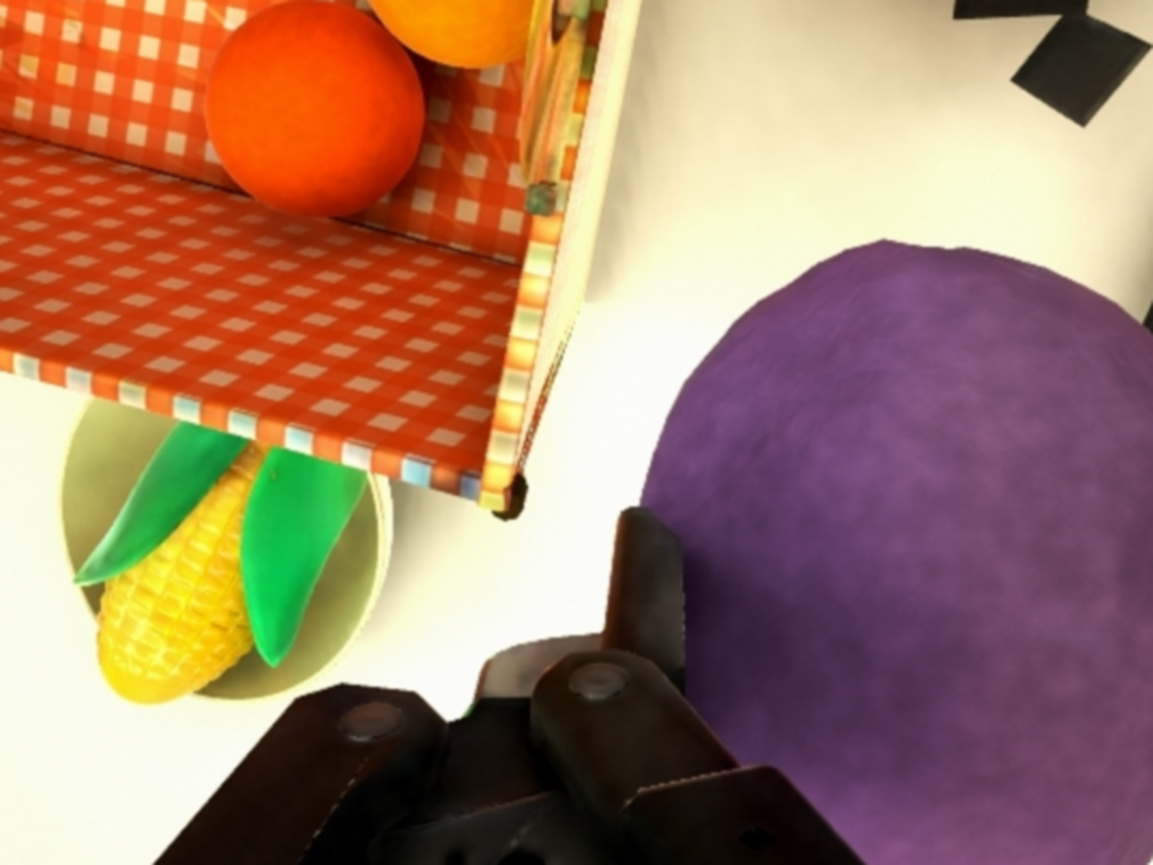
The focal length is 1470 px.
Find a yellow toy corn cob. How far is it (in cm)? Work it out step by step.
Position in the image: (247, 541)
Edges: (114, 525), (304, 613)
Apparent size = √((304 - 114)² + (613 - 525)²) = 209 px
Actual size ≈ 4.5 cm
Depth = focal length × actual size / apparent size = 1470 × 4.5 / 209 = 31.7 cm
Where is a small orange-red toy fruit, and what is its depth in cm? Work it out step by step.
Position in the image: (295, 136)
Edges: (236, 30), (392, 186)
Apparent size = √((392 - 236)² + (186 - 30)²) = 221 px
Actual size ≈ 4.4 cm
Depth = focal length × actual size / apparent size = 1470 × 4.4 / 221 = 29.3 cm
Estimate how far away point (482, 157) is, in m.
0.330
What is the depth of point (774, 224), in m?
0.317
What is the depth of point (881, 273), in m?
0.153
